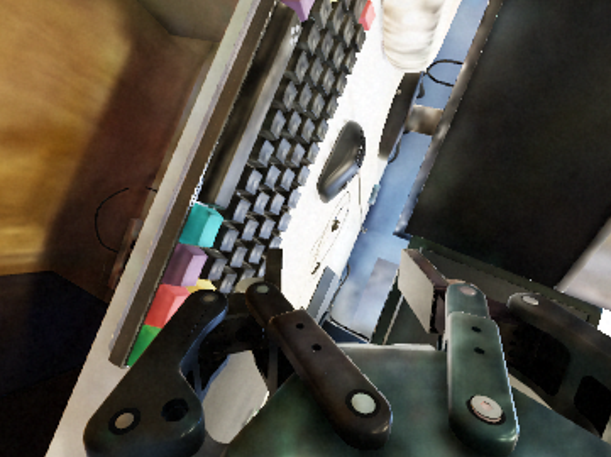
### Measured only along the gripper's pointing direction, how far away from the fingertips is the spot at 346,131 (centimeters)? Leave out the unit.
26.7

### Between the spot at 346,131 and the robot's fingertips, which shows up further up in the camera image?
the spot at 346,131

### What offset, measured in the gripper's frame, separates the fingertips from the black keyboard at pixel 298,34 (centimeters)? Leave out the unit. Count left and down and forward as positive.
2.1, -11.5, 6.0

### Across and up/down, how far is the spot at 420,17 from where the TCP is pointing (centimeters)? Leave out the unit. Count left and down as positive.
-12.3, -17.0

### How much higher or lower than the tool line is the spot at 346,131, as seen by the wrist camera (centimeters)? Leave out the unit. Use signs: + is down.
-4.8

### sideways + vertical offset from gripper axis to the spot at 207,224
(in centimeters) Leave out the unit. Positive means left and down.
7.0, -1.6

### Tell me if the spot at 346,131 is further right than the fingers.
yes

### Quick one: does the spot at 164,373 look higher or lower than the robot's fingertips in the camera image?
lower

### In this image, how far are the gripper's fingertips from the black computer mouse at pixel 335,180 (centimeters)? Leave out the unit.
24.6

